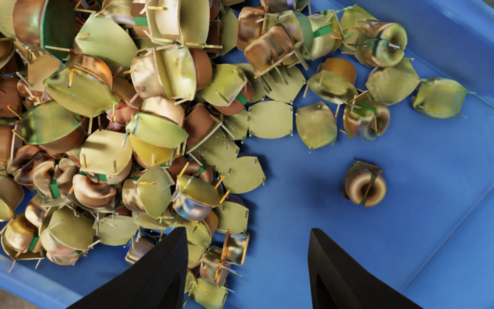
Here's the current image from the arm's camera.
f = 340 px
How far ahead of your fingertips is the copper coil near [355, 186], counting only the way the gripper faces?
about 11.3 cm
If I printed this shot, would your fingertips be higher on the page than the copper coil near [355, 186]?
no
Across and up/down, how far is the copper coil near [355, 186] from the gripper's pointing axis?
right 7.4 cm, down 5.1 cm
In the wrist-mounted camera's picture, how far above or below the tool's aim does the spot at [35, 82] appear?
up 2.7 cm
